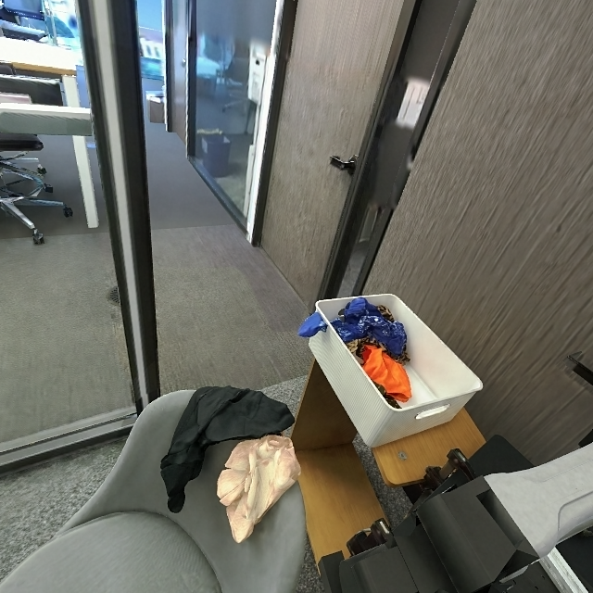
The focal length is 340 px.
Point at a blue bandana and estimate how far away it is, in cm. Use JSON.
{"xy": [357, 313], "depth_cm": 101.8}
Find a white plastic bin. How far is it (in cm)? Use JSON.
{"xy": [448, 386], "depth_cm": 91.8}
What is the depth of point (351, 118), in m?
1.640
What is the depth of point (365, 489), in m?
1.373
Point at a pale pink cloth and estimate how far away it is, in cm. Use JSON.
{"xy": [267, 472], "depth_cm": 59.2}
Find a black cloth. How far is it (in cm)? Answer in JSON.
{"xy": [223, 412], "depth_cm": 62.7}
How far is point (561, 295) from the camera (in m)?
0.827
